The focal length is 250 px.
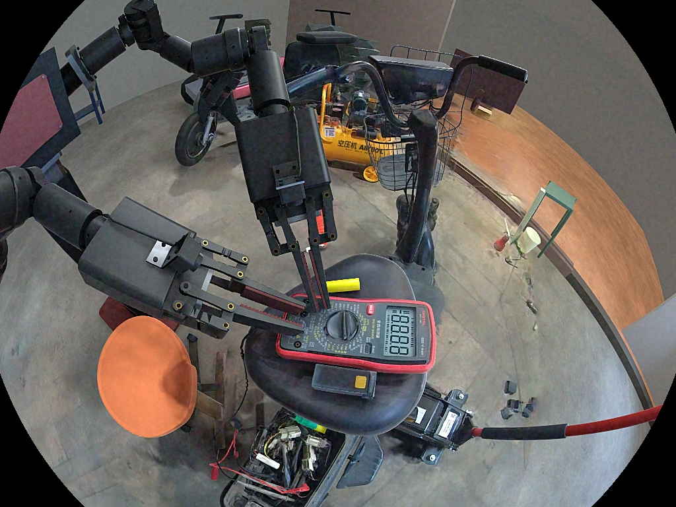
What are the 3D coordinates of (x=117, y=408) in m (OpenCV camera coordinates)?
(-0.537, 0.379, 0.343)

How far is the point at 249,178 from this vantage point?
24.6 centimetres

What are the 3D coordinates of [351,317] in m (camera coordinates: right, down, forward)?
(0.016, 0.076, 0.289)

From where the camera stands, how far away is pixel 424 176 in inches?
27.68

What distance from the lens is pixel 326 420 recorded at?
0.238 m

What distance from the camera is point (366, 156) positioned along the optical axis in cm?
155.4

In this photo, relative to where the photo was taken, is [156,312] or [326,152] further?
[326,152]

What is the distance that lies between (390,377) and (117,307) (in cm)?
129.9

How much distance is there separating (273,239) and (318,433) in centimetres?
43.5

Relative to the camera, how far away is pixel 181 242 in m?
0.180

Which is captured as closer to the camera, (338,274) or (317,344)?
(317,344)

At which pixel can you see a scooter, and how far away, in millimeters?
(398, 78), 448 millimeters

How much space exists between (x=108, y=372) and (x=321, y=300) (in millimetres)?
623

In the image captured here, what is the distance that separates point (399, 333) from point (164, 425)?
0.565 meters

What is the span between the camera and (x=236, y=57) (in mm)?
232

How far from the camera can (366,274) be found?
365 mm

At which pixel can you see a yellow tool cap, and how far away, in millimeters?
[334,284], 336 millimeters

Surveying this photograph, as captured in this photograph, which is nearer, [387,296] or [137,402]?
[387,296]

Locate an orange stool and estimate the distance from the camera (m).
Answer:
[136,368], 0.415 m

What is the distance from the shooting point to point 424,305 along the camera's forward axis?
29.3 centimetres

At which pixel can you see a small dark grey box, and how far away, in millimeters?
[342, 382], 239 millimeters
